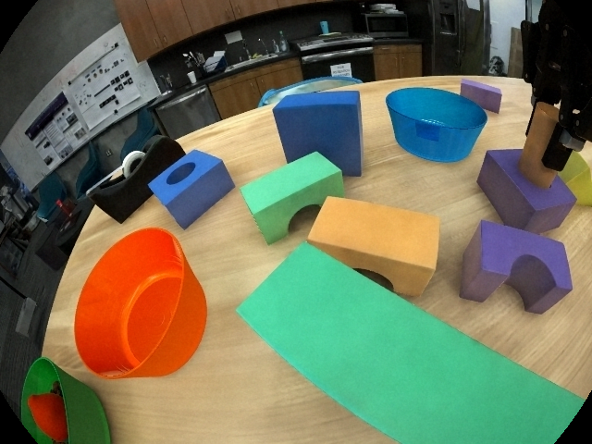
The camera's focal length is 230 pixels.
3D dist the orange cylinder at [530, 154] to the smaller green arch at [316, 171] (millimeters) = 181
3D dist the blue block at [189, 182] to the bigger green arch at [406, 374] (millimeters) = 227
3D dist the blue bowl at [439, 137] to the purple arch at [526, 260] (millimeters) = 136
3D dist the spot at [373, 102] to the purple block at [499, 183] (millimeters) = 260
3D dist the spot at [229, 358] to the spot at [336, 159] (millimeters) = 188
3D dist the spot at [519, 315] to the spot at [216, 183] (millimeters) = 290
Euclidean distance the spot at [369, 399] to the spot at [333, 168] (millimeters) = 155
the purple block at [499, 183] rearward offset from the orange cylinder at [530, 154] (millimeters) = 32
